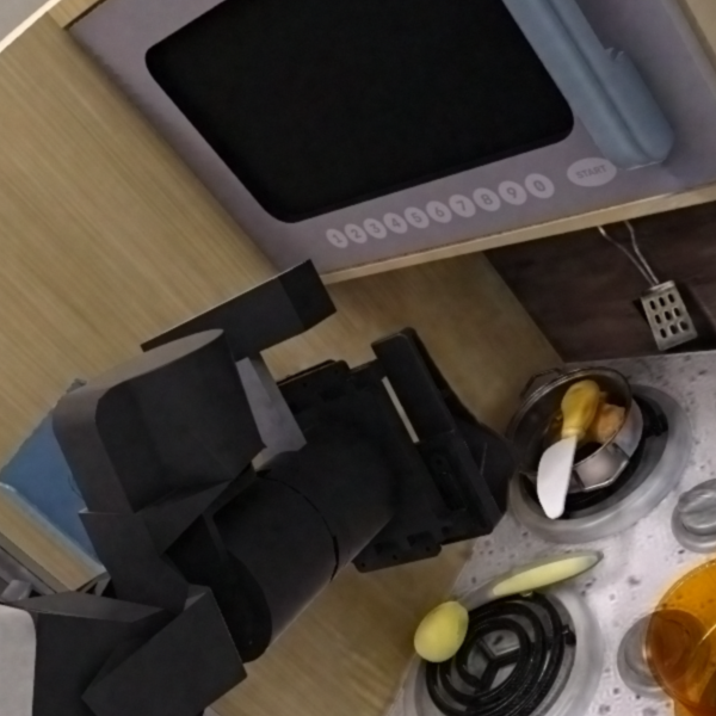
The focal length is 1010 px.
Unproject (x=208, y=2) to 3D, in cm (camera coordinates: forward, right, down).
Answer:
(48.4, -7.2, -17.1)

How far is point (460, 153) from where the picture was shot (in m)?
0.488

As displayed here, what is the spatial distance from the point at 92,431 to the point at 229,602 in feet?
0.271

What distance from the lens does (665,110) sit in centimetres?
40.4

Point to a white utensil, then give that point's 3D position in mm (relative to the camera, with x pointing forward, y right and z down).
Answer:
[555,480], at (643, 124, 77)

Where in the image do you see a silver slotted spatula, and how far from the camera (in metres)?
[681,335], 0.690 metres

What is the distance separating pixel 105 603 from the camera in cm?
36.6

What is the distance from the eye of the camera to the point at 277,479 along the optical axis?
1.363 ft

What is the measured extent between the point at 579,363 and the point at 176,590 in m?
0.512

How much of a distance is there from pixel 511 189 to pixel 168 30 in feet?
0.634

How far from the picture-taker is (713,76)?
1.275 feet

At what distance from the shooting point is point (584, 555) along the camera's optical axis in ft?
2.036

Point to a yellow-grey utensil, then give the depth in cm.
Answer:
(451, 622), 63.9 cm

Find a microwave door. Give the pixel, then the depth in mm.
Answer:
(345, 150), 528 mm

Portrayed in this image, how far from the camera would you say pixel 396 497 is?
45.6cm

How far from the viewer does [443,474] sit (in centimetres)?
46.3

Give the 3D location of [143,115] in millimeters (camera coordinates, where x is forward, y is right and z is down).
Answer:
(579, -123, -140)

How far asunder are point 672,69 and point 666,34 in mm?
16

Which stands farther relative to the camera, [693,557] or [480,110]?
[693,557]

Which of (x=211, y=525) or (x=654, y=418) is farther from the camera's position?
(x=654, y=418)

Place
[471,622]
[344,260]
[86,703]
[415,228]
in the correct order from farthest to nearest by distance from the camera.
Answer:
1. [471,622]
2. [344,260]
3. [415,228]
4. [86,703]
